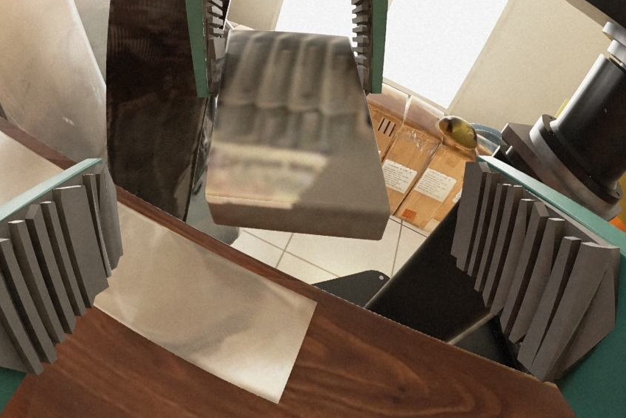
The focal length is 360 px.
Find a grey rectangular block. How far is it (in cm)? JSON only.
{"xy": [292, 177], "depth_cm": 11.3}
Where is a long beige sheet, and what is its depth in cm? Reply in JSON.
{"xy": [238, 303], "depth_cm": 29.5}
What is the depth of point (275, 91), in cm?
13.3
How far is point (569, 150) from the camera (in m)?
0.288
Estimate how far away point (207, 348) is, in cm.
26.2
